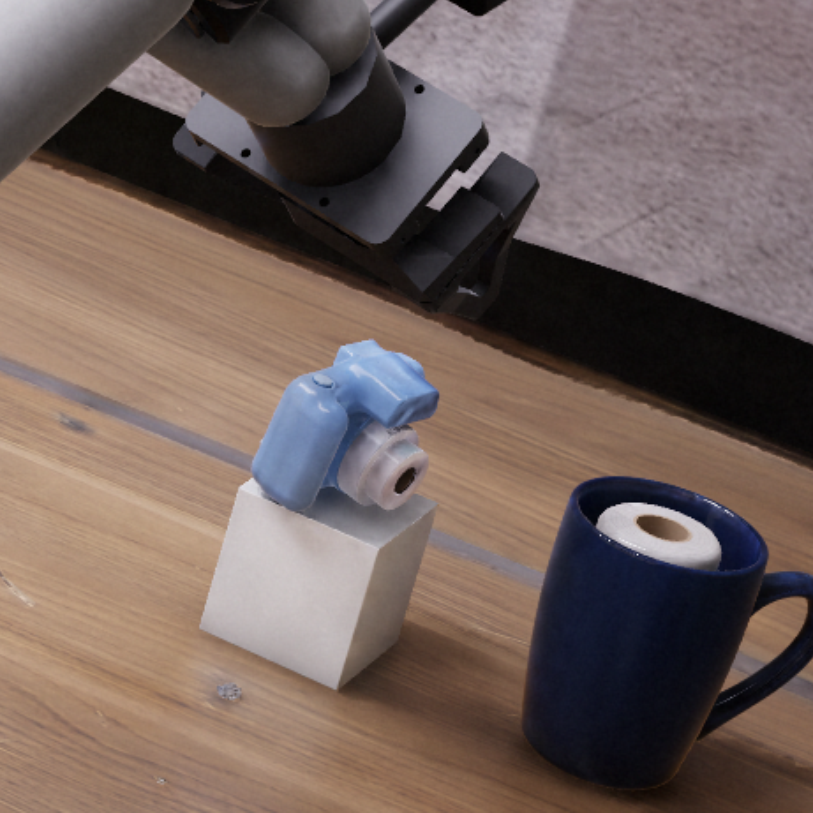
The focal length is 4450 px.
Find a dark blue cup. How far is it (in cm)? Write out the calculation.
Pixel: (633, 683)
Edges: (623, 789), (719, 502)
Apparent size = √((719 − 623)² + (789 − 502)²) = 303 px
Physical size ≈ 12.3 cm
Distance from the camera = focal length × physical size / apparent size = 4450 × 12.3 / 303 = 180.6 cm
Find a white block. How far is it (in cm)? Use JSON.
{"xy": [353, 593], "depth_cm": 178.5}
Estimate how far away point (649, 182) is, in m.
2.115
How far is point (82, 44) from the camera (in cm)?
148.4
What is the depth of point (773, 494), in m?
2.112
